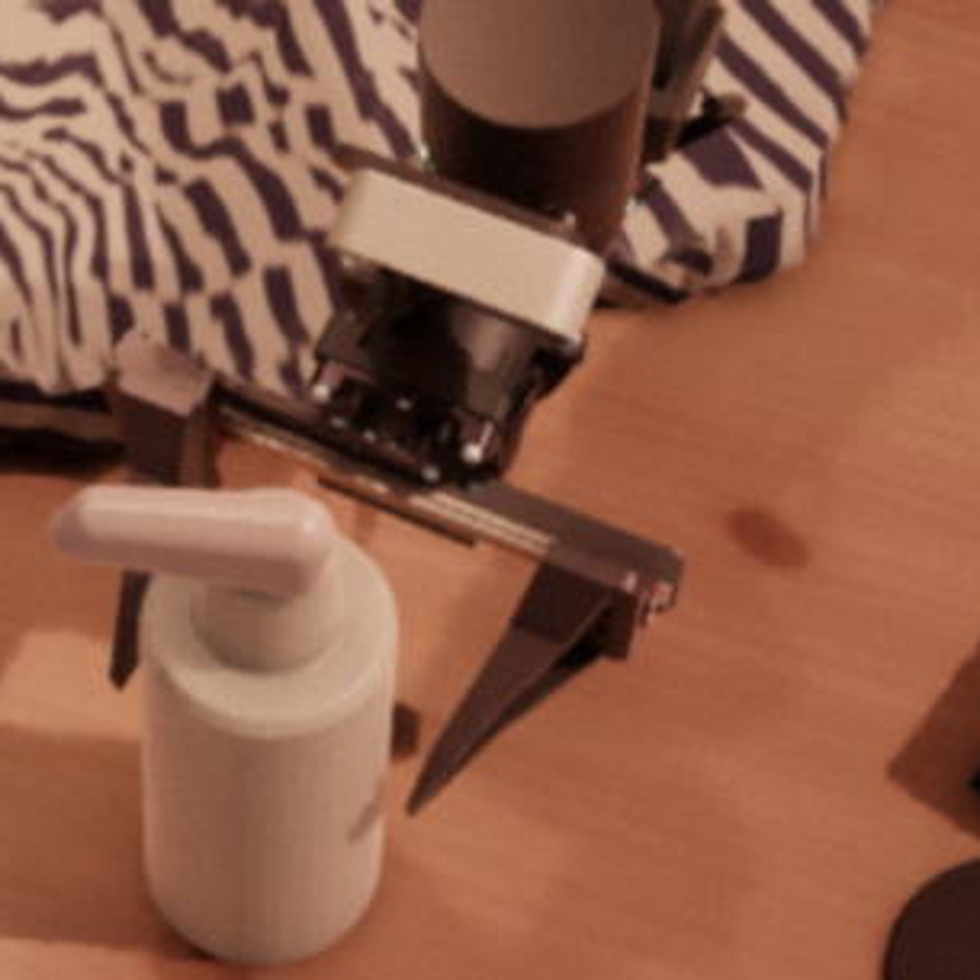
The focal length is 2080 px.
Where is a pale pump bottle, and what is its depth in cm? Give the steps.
Pixel: (232, 824)
Opposite edges: (142, 748), (387, 748)
Apparent size = 387 - 142 = 245 px
Real size: about 6.5 cm
Distance = focal length * real size / apparent size = 2080 * 6.5 / 245 = 55.2 cm
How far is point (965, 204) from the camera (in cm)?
79.6
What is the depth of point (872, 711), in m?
0.674
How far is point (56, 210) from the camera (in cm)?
74.2
